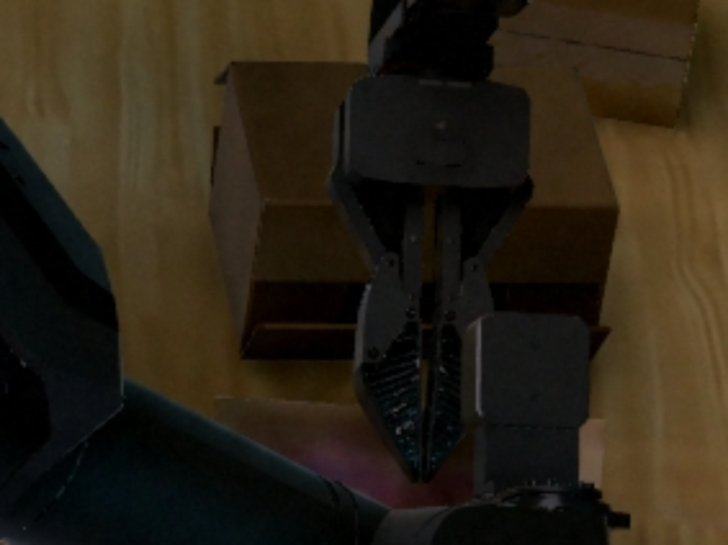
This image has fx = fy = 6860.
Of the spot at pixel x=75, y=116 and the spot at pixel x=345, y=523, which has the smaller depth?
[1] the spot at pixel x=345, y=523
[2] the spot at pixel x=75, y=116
1
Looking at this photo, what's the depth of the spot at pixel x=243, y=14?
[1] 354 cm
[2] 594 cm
1
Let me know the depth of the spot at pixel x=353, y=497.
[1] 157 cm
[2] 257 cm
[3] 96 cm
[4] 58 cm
2
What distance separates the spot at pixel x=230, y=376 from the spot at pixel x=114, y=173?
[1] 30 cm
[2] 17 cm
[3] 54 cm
2
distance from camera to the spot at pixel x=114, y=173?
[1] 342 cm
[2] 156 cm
1
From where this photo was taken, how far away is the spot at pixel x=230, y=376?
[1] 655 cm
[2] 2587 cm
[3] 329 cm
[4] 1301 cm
3
